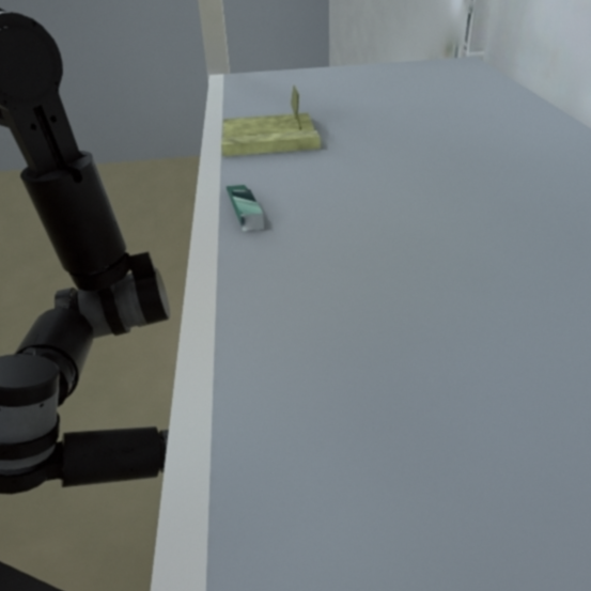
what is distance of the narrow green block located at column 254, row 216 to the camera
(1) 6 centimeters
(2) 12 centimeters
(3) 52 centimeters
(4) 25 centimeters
3
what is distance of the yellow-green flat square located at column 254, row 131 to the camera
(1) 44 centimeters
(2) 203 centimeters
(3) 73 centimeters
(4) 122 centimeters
3
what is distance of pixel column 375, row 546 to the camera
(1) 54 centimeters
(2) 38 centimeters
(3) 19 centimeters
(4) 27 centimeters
4
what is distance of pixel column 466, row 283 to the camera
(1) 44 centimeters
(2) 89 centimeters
1
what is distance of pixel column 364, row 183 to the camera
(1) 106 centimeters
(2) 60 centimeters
2
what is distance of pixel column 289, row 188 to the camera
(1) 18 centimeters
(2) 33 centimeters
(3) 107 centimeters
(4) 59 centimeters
4
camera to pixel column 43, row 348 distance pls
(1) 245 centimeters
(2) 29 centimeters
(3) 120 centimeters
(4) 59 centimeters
4
